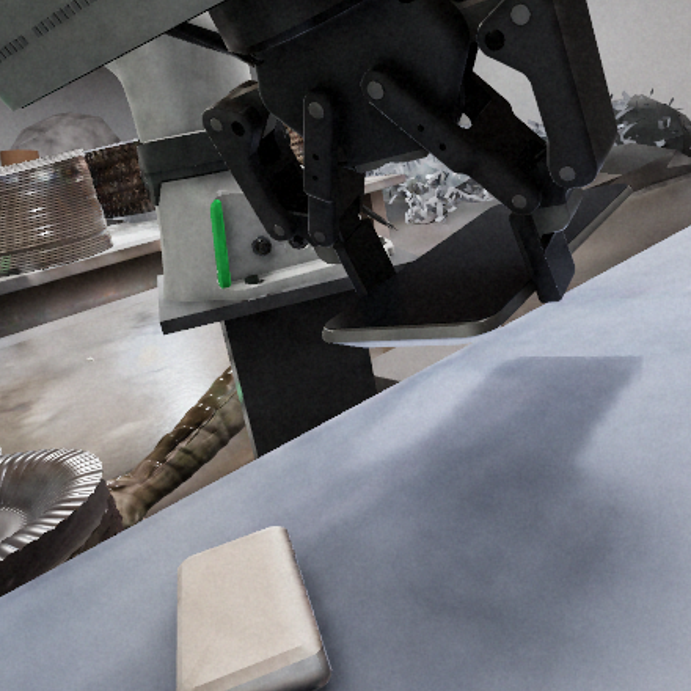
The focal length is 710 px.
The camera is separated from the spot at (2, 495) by 53.9 centimeters.
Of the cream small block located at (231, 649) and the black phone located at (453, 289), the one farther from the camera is the black phone.
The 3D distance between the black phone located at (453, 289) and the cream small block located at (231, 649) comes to 14.4 centimeters.
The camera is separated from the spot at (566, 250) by 25.5 centimeters.
